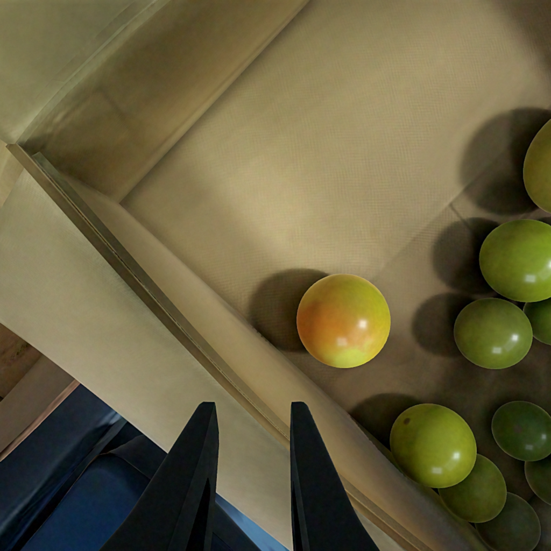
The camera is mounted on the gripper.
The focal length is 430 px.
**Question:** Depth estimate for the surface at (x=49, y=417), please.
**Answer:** About 46.6 cm.

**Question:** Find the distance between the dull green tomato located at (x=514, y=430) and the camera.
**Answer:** Depth: 23.7 cm.

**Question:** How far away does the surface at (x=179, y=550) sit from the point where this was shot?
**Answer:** I'd estimate 6.5 cm.

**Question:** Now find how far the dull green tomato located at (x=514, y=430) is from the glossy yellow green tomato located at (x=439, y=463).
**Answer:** My estimate is 5.5 cm.

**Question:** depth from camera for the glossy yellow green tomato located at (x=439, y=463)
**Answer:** 21.6 cm or so.

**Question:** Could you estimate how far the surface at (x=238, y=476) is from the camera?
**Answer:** The surface at (x=238, y=476) sits about 20.7 cm away.

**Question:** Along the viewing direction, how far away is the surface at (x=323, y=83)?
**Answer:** Looks like 23.5 cm.

